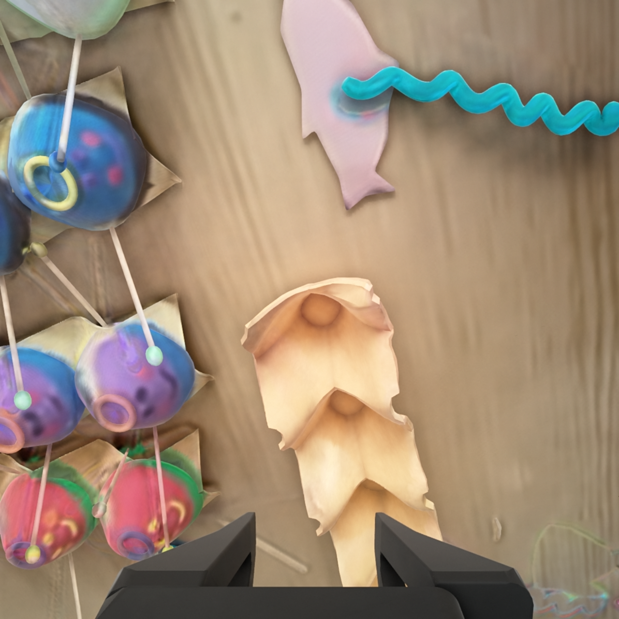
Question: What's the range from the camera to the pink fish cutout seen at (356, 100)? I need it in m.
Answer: 0.20

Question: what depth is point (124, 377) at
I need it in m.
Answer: 0.21

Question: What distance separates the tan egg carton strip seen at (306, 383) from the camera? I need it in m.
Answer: 0.22

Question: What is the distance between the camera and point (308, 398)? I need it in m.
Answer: 0.22

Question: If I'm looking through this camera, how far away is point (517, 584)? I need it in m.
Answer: 0.12

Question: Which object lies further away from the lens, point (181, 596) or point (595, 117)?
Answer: point (595, 117)

